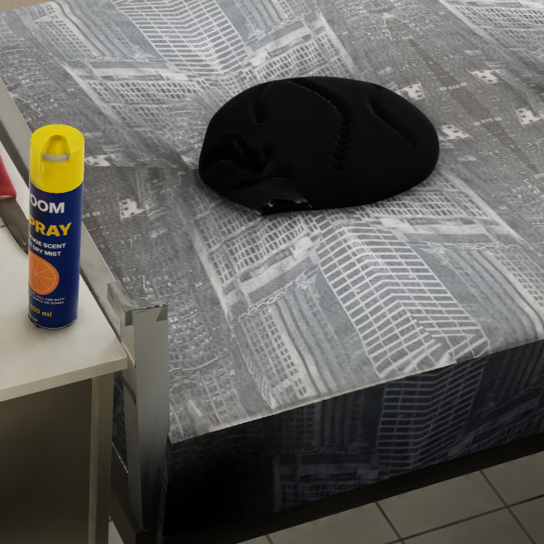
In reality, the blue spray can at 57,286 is 0.2 feet wide.
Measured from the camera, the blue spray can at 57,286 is 5.7 feet away.
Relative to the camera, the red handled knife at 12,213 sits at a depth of 6.4 feet.
